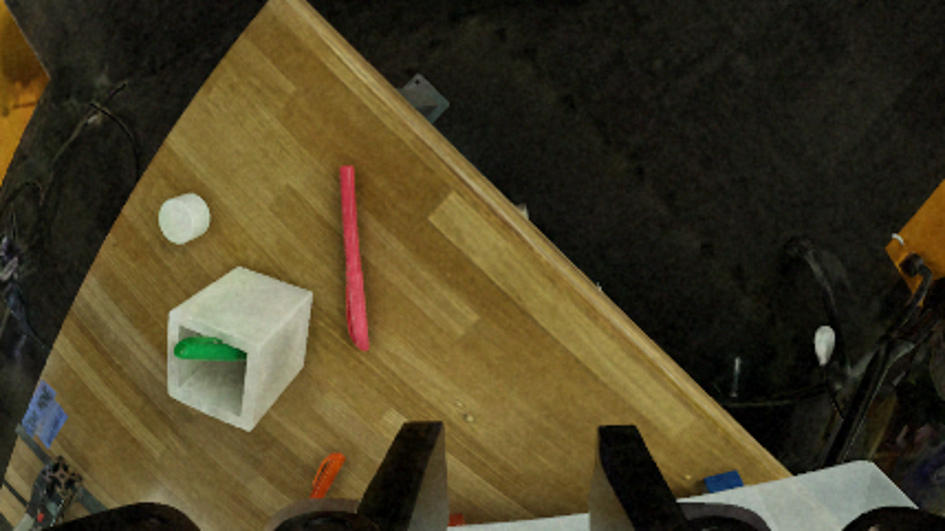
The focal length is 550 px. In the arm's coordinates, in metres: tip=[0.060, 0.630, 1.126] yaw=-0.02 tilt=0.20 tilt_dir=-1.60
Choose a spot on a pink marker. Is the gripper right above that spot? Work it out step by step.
Pink marker: pixel (346, 192)
Going straight down, the gripper lands at: (526, 130)
Offset right in the image ≈ -0.121 m
Offset up in the image ≈ 0.004 m
Image right, in the arm's axes = (cos(yaw), sin(yaw)) = (cos(-0.02), sin(-0.02)) = (1.000, -0.020)
Image up, in the arm's axes = (-sin(yaw), cos(yaw)) = (0.020, 1.000)
Move = offset right × image right + offset up × image up = -0.121 × (1.000, -0.020) + 0.004 × (0.020, 1.000) = (-0.121, 0.006) m
New position = tip + move = (0.060, 0.630) + (-0.121, 0.006) = (-0.061, 0.636) m
Distance to move = √((-0.121)² + 0.006²) = 0.121 m
Lined up (within 0.02 m)? 0.121 ≥ 0.02, so no
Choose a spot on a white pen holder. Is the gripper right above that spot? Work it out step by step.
White pen holder: pixel (236, 388)
Going straight down, the gripper lands at: (526, 130)
Offset right in the image ≈ -0.199 m
Offset up in the image ≈ -0.123 m
Image right, in the arm's axes = (cos(yaw), sin(yaw)) = (cos(-0.02), sin(-0.02)) = (1.000, -0.020)
Image up, in the arm's axes = (-sin(yaw), cos(yaw)) = (0.020, 1.000)
Move = offset right × image right + offset up × image up = -0.199 × (1.000, -0.020) + (-0.123) × (0.020, 1.000) = (-0.201, -0.119) m
New position = tip + move = (0.060, 0.630) + (-0.201, -0.119) = (-0.141, 0.511) m
Distance to move = √((-0.201)² + (-0.119)²) = 0.234 m
Lined up (within 0.02 m)? 0.234 ≥ 0.02, so no
